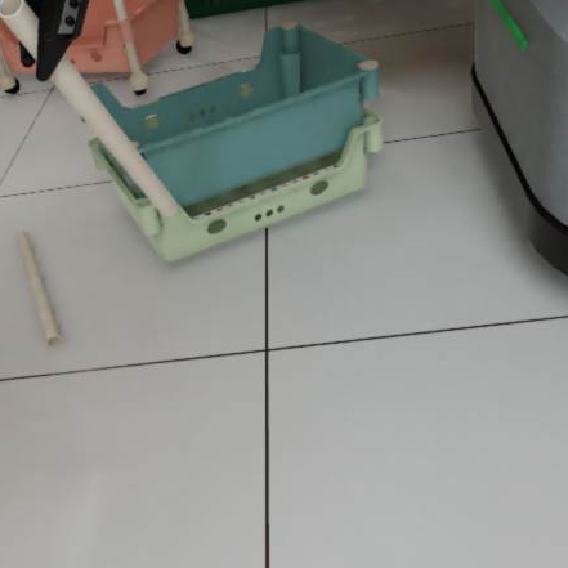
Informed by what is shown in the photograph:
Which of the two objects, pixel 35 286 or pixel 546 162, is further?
pixel 35 286

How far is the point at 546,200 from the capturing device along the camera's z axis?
71.3 centimetres

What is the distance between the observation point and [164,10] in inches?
55.14

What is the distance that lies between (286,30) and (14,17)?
26.36 inches

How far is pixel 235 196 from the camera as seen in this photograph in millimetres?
1031

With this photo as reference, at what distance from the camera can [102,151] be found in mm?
997

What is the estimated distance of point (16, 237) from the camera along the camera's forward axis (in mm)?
1002

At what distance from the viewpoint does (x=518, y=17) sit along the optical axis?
759mm

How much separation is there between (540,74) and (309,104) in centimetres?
27.4

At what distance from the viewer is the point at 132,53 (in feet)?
4.30

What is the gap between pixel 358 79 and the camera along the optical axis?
89.5 centimetres

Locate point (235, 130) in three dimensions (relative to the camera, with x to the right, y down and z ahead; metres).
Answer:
(-0.053, -0.166, 0.851)

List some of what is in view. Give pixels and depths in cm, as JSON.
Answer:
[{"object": "teal tray", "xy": [215, 153], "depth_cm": 85.9}]

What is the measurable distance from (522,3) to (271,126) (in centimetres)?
27.9

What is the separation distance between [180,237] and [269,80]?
294mm

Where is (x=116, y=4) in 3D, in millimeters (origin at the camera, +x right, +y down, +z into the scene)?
(-270, -450, 1262)

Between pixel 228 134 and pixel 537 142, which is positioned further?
pixel 228 134

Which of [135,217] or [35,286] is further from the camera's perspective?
[135,217]
